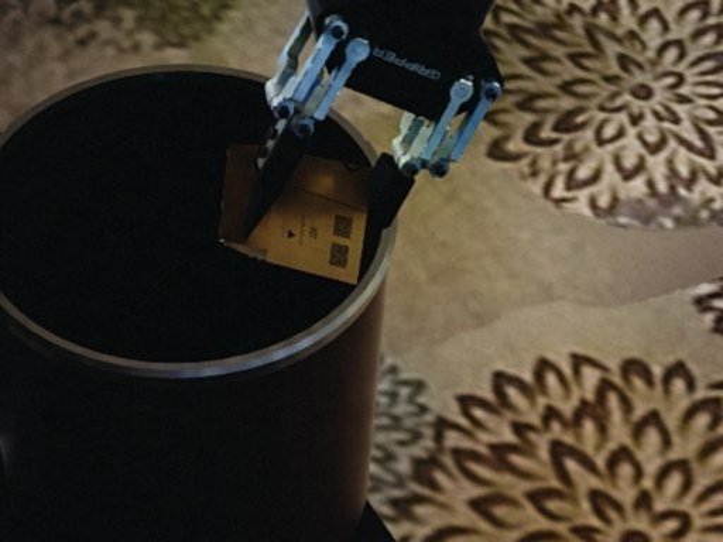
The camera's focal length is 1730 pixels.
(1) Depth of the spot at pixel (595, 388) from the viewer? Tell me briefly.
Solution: Maybe 2.19 m.
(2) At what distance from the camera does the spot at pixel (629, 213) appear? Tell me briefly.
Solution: Roughly 2.40 m.
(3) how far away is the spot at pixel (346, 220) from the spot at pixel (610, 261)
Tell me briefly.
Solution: roughly 1.60 m
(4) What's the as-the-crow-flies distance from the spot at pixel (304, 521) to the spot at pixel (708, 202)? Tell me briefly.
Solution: approx 1.57 m
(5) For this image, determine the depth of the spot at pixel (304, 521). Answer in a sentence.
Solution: It's 0.96 m away.
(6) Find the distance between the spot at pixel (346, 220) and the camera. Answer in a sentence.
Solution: The camera is 0.78 m from the spot at pixel (346, 220).
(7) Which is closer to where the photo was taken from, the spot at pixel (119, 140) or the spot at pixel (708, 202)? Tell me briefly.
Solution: The spot at pixel (119, 140), I think.
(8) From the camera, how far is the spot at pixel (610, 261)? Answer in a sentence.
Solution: It's roughly 2.34 m from the lens.
